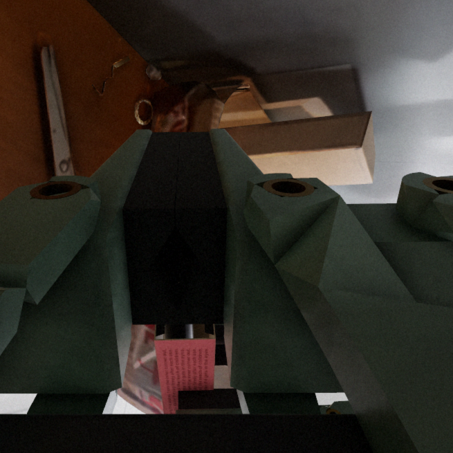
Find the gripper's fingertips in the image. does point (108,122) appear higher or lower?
Point (108,122) is higher in the image.

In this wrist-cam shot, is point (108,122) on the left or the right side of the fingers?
The lateral correction needed for point (108,122) is to the left.

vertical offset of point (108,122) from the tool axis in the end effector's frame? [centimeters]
For the arm to point straight at point (108,122), its up/down shift in gripper coordinates is 3.0 cm down.

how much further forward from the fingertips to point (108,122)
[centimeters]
In the gripper's forward direction, the gap from the tips to point (108,122) measures 21.7 cm.

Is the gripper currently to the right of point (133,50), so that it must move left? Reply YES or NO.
YES

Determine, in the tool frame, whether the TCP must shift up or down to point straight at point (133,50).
In the gripper's own frame, the vertical direction toward point (133,50) is up.

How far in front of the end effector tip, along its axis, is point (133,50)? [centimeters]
Projected onto the approach axis, the distance from the fingertips to point (133,50) comes to 25.6 cm.

